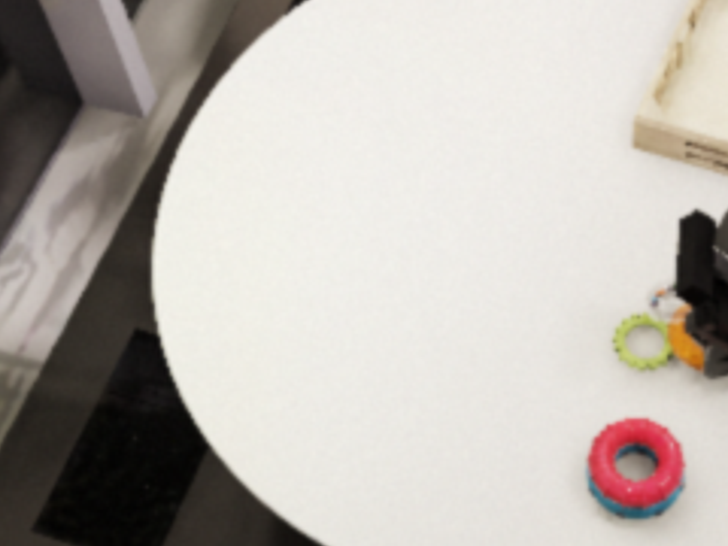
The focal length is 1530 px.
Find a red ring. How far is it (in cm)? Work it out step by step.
Pixel: (665, 477)
Opposite edges: (603, 430), (670, 497)
Span in pixels = √((670 - 603)² + (497 - 430)²) = 95 px
Physical span ≈ 9.1 cm
Depth = focal length · physical span / span in pixels = 1530 · 9.1 / 95 = 146.6 cm
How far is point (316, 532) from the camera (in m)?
1.558
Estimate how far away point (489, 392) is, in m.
1.621
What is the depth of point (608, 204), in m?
1.734
